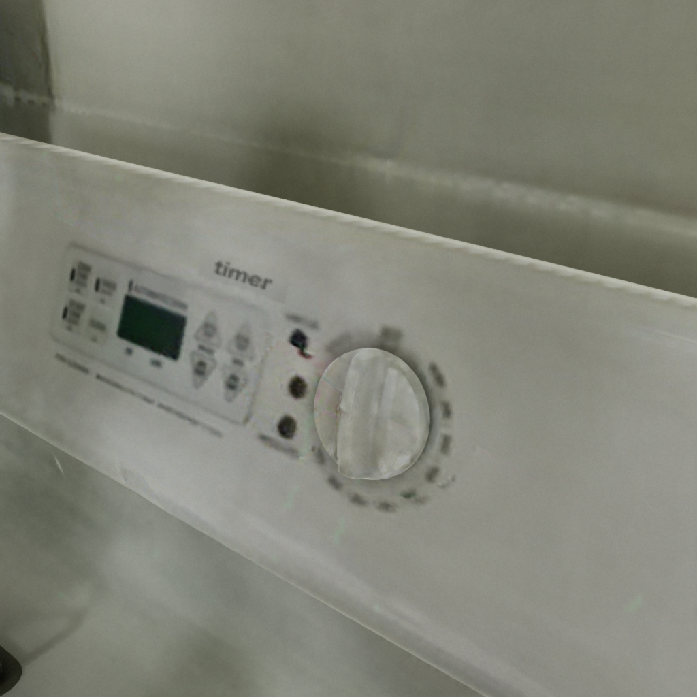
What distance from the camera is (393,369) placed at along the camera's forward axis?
0.947ft

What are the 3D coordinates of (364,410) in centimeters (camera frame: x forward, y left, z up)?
(28.9, -0.6, -2.3)

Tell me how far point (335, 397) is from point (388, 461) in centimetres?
3.3

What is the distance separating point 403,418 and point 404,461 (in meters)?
0.016

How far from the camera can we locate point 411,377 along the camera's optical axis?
0.287m

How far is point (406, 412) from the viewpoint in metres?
0.287

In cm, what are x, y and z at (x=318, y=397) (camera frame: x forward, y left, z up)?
(31.0, 1.2, -2.0)

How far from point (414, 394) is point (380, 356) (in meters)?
0.020

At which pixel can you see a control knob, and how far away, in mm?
(388, 435), 291 mm

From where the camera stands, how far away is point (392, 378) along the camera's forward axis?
0.289m

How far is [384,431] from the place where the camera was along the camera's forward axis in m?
0.291

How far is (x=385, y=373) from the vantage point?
29.0 centimetres

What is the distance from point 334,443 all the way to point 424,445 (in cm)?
3.8

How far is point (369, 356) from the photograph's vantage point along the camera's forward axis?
0.955ft

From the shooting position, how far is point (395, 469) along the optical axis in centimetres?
29.2
